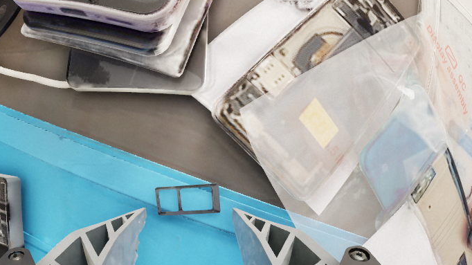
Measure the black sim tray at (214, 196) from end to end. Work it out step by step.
True size ~ 3.0 cm
Edges: (156, 202), (219, 197)
Size in pixels = sqrt((219 - 156)**2 + (202 - 197)**2) = 63 px
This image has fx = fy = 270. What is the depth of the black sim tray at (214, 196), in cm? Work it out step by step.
Distance = focal length * true size / size in pixels = 270 * 3.0 / 63 = 12.9 cm
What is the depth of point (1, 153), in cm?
12.5
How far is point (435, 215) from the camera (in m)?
0.13
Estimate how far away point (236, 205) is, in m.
0.13
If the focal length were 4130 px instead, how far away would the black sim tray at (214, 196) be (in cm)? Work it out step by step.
Distance = focal length * true size / size in pixels = 4130 * 3.0 / 63 = 196.7 cm
